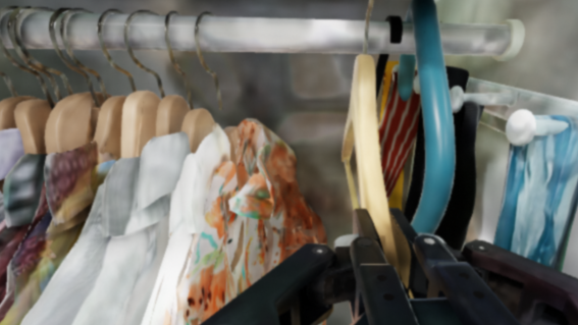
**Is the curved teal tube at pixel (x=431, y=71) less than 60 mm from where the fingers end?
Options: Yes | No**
No

